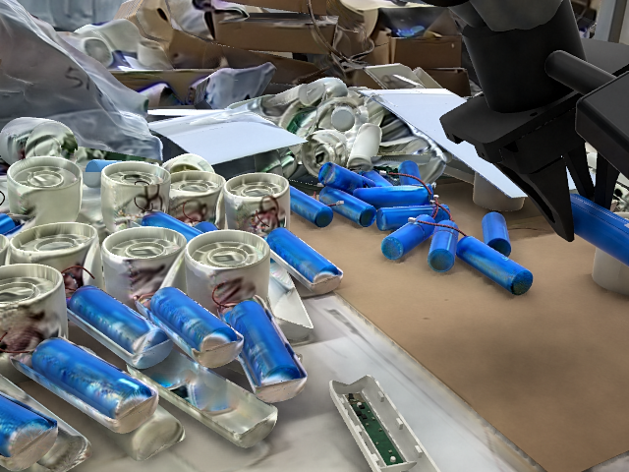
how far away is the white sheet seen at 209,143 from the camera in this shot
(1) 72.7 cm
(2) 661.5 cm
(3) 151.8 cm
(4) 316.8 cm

(1) 72.7 cm

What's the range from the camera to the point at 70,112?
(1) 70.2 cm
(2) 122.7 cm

(1) 70.2 cm

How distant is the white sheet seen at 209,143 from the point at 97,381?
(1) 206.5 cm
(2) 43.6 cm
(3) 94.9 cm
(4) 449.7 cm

(2) 43.6 cm

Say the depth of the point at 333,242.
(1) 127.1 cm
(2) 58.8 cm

(2) 58.8 cm

